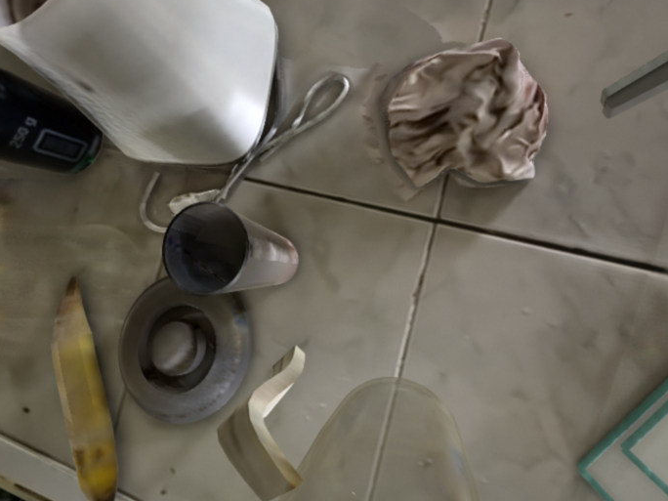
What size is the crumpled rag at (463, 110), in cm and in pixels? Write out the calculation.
Physical size ~ 11.2 cm
Edge pixels: (450, 49), (480, 181)
Apparent size = sqrt((480 - 450)**2 + (181 - 49)**2) = 135 px
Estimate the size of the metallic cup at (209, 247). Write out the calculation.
Physical size ~ 8.8 cm
Edge pixels: (162, 256), (280, 235)
Apparent size = sqrt((280 - 162)**2 + (256 - 235)**2) = 120 px
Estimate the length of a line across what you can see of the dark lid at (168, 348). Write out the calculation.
Physical size ~ 12.9 cm
Edge pixels: (119, 337), (246, 367)
Apparent size = sqrt((246 - 119)**2 + (367 - 337)**2) = 130 px
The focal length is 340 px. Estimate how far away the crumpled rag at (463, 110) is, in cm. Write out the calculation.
Depth = focal length * physical size / apparent size = 340 * 11.2 / 135 = 28.2 cm
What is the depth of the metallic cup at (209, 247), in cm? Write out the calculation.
Depth = focal length * physical size / apparent size = 340 * 8.8 / 120 = 24.9 cm
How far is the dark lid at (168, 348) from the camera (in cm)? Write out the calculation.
Depth = focal length * physical size / apparent size = 340 * 12.9 / 130 = 33.7 cm
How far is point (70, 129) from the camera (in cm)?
34.5
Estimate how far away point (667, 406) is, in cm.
24.3
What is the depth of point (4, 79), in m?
0.30
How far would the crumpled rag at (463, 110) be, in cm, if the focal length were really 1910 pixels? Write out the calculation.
Depth = focal length * physical size / apparent size = 1910 * 11.2 / 135 = 158.5 cm
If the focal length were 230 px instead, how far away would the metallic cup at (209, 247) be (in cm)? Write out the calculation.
Depth = focal length * physical size / apparent size = 230 * 8.8 / 120 = 16.9 cm
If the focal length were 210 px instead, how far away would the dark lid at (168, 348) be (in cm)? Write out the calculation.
Depth = focal length * physical size / apparent size = 210 * 12.9 / 130 = 20.8 cm
